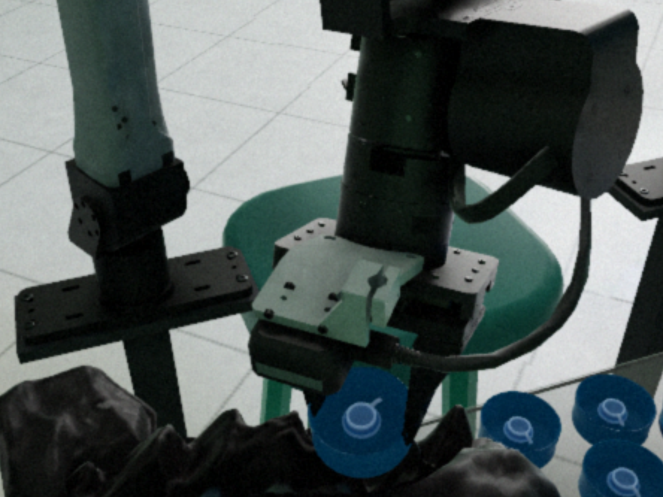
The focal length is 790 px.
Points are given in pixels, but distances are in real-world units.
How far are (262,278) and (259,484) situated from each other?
33.4 centimetres

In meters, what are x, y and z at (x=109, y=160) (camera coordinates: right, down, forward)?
(-0.160, -0.063, 0.568)

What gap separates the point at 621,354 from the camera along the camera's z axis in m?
1.046

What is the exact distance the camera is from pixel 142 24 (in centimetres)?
53.2

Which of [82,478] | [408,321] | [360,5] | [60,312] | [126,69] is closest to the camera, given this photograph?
[360,5]

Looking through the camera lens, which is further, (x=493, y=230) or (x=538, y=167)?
(x=493, y=230)

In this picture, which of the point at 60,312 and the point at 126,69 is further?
the point at 60,312

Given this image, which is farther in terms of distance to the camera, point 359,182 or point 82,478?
point 82,478

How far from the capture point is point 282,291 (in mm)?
332

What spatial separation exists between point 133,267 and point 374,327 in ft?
0.712

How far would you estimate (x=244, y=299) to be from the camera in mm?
705

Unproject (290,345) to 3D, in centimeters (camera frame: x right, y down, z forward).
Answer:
(-1.7, 3.9, 32.0)

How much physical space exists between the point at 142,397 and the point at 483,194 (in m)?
0.423

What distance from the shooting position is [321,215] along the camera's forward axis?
852 millimetres

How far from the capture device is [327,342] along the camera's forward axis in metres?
0.319

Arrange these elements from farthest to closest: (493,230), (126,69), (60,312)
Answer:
(493,230) > (60,312) > (126,69)

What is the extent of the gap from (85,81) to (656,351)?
784 mm

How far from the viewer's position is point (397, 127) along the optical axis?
350 mm

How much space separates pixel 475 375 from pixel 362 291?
60.2cm

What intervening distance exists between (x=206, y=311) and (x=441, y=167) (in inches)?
15.05

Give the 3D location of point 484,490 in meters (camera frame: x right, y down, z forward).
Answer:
(0.080, 0.127, 0.413)

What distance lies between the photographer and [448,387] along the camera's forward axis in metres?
0.871

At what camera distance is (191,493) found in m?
0.445
